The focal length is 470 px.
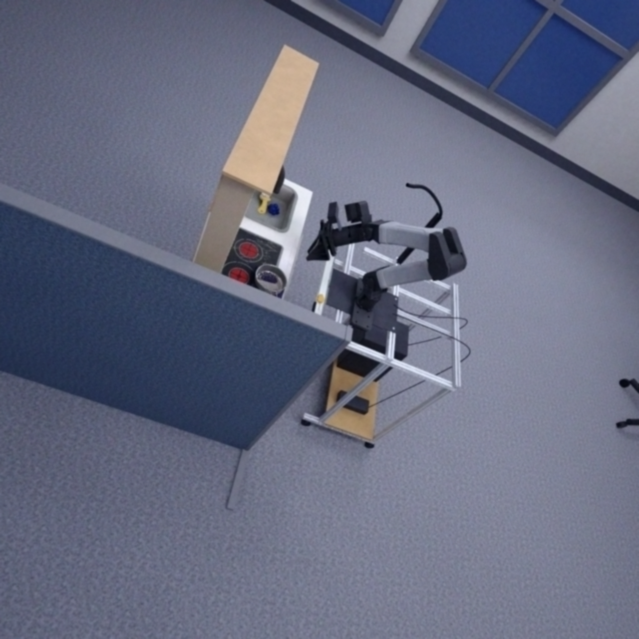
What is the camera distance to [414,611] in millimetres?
1759

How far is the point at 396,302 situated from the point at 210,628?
3.923ft

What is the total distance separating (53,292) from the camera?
3.933ft

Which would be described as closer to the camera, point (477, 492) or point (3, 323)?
point (3, 323)

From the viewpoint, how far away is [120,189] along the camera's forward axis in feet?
7.32

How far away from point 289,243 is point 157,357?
1.840ft

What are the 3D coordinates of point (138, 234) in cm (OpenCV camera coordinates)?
(-81.6, -38.1, 214.0)

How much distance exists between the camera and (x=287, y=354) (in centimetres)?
124.7

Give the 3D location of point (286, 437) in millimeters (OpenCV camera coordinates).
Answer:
(-132, 477, 1917)

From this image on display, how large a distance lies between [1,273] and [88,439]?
26.82 inches

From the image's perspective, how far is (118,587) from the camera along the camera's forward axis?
1433 mm

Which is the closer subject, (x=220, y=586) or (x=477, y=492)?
(x=220, y=586)

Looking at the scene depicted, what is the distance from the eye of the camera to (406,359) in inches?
95.05

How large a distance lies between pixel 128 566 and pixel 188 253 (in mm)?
1297

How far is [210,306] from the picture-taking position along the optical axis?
1139 millimetres

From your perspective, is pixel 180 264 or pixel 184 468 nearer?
pixel 180 264

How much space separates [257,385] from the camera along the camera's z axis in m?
1.40
